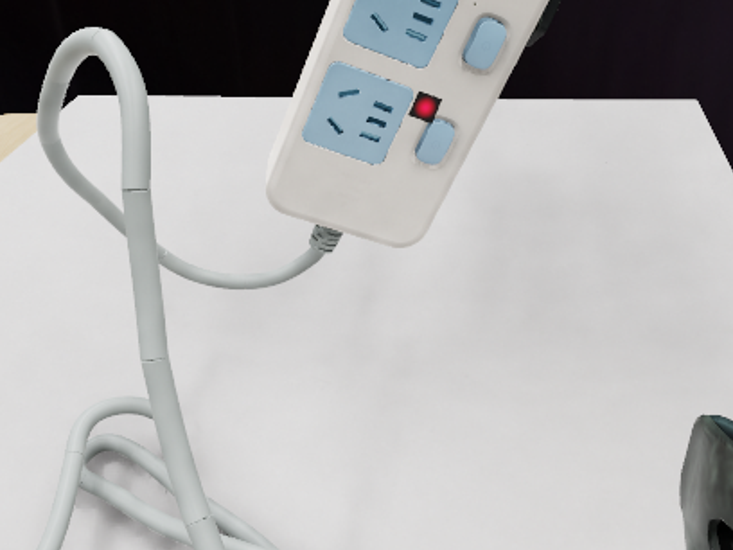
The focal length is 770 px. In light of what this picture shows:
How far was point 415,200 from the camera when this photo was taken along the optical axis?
311 mm

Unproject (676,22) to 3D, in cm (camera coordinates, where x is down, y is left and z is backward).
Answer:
(-41.7, -50.9, -125.9)

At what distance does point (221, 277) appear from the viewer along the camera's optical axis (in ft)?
1.130

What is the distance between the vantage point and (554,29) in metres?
1.291

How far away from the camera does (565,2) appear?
126.1 cm

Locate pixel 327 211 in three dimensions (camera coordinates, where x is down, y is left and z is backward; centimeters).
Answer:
(-2.6, 1.6, -30.9)

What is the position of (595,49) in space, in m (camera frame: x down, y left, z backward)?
(-0.381, -0.385, -1.288)

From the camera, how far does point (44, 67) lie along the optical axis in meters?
1.516

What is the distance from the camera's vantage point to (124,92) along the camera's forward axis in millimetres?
183

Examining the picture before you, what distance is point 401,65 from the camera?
279 millimetres

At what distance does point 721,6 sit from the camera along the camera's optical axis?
4.063 feet

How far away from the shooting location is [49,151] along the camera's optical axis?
0.265 metres

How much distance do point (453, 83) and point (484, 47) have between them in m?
0.018
